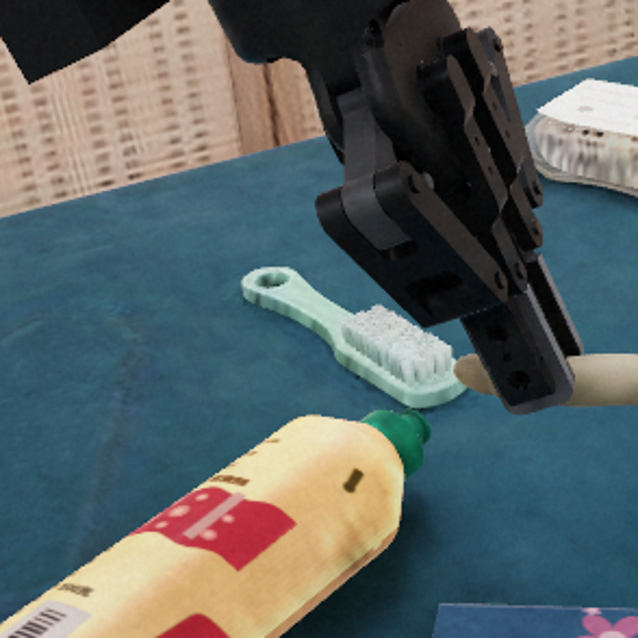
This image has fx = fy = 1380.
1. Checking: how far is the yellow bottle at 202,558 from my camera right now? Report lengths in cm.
43.8
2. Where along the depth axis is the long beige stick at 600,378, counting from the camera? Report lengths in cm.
40.5
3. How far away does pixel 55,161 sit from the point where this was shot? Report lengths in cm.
108.9
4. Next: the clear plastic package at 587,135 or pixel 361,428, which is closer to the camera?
pixel 361,428
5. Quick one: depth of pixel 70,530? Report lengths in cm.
55.5
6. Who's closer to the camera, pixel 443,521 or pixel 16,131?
pixel 443,521
